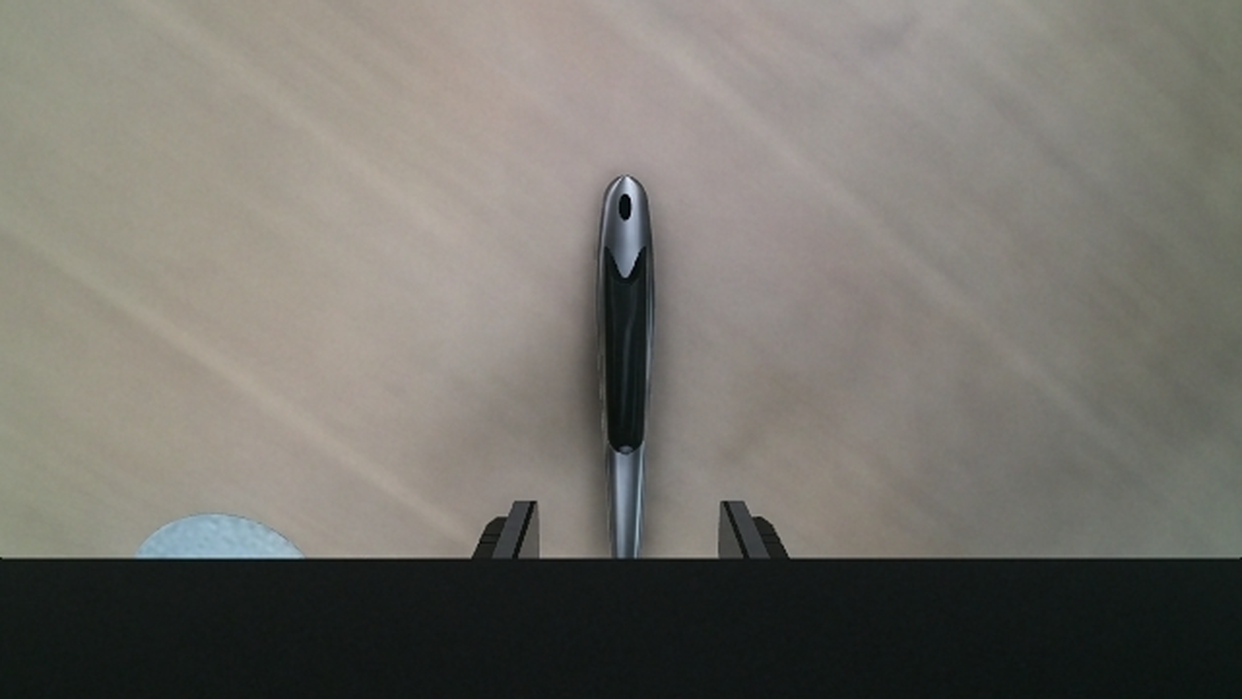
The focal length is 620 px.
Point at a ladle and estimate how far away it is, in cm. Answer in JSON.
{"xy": [620, 414], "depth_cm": 21.0}
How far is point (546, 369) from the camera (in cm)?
22.6
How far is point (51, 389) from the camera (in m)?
0.226
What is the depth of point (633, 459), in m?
0.222
